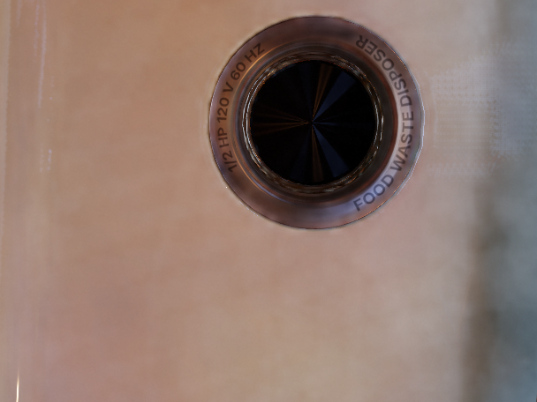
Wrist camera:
Does the sink drain at column 354, row 122 lie on the left-hand or right-hand side of the gripper?
Answer: Right.
Does the spot at pixel column 344, row 139 lie on the left-hand or right-hand side of the gripper?
Answer: Right.
Does the spot at pixel column 268, row 116 lie on the left-hand or right-hand side of the gripper?
Answer: Right.
Does the spot at pixel column 316, row 100 lie on the left-hand or right-hand side of the gripper?
Answer: Right.
Quick check: fingertips to the sink drain at column 354, row 122, along the approach axis, how far, in cm?
Answer: 39.6cm.
How far ahead along the tool axis is the spot at pixel column 316, row 100 from the TCP, in cm?
Answer: 40.0cm.
vertical offset, wrist-cam image, gripper line to the spot at pixel column 268, row 116
Answer in cm.
Answer: Up: 0.3cm.
Is the gripper going to be short of the spot at pixel column 344, row 139 even after moving 84cm in the direction it points?
Answer: No.
